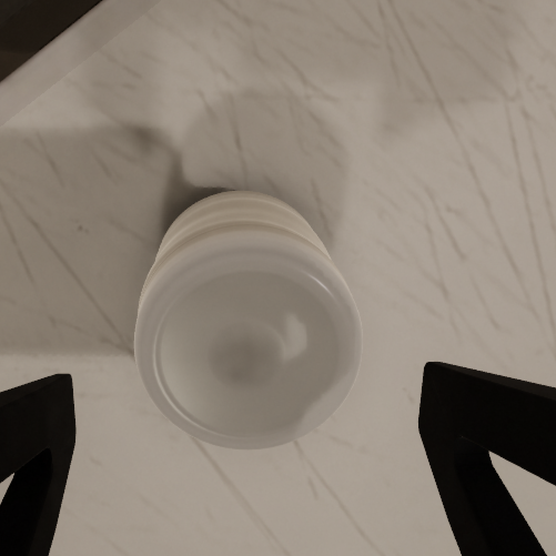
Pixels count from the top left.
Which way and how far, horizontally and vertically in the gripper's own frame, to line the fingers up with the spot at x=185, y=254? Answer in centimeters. Left: 1.2 centimeters, up: 2.1 centimeters.
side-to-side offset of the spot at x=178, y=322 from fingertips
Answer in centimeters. Left: 1.4 centimeters.
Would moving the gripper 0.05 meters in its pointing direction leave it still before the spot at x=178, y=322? Nope.
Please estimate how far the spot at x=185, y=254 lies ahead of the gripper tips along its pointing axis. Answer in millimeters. 25 millimeters.
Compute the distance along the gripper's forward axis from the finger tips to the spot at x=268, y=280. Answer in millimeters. 20 millimeters.
